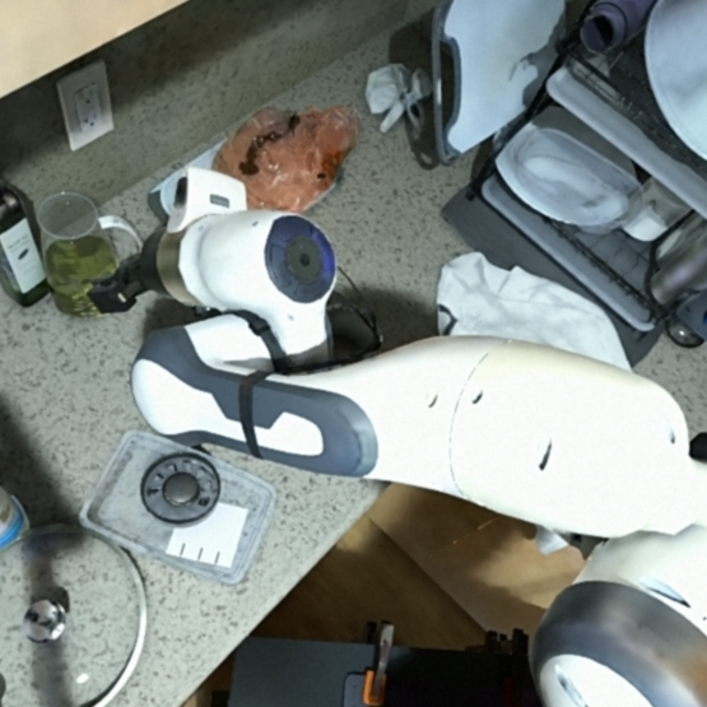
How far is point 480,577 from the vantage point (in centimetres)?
144.0

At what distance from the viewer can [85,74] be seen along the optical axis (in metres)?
0.845

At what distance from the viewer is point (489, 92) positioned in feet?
3.467

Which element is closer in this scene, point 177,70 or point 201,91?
point 177,70

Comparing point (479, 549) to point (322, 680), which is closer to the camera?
point (322, 680)

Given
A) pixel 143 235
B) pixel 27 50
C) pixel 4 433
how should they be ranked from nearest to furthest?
1. pixel 27 50
2. pixel 4 433
3. pixel 143 235

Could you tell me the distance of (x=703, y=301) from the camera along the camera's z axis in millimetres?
1158

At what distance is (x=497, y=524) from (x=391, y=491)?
1.027ft

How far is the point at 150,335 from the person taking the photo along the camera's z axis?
0.547 meters

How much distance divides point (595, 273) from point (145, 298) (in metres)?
0.749

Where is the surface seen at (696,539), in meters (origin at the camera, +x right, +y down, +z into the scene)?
(0.178, 0.097, 0.340)

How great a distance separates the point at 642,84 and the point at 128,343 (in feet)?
2.797

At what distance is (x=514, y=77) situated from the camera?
108.9 centimetres

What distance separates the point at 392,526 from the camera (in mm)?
1619

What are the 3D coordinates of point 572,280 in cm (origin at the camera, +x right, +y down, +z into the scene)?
(39.0, -12.7, 119.4)

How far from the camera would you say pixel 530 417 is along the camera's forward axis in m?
0.361

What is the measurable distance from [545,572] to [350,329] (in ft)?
1.993

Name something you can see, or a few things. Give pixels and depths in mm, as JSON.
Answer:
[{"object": "clear jug", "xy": [70, 265], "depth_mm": 863}, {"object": "white cutting board", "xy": [520, 4], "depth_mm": 1027}, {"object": "glass pot lid", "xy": [26, 626], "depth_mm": 718}]
